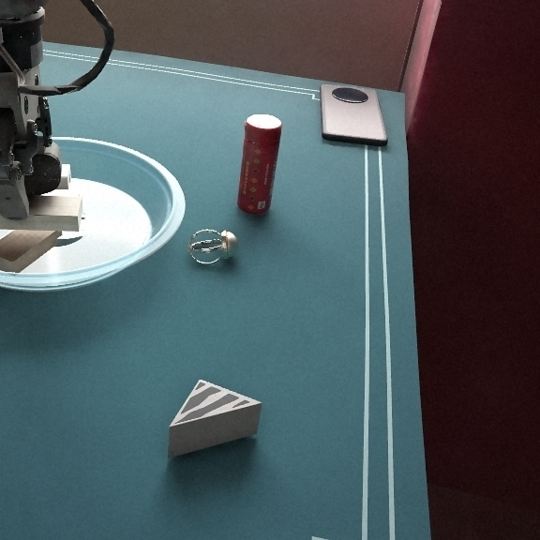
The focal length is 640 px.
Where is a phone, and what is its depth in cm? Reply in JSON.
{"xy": [354, 114], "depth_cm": 79.9}
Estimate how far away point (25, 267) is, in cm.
51.5
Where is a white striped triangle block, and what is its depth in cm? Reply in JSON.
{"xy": [207, 415], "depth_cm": 38.0}
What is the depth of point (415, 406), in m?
0.44
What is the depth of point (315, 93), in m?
0.87
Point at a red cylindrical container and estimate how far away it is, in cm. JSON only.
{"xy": [255, 186], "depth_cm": 59.3}
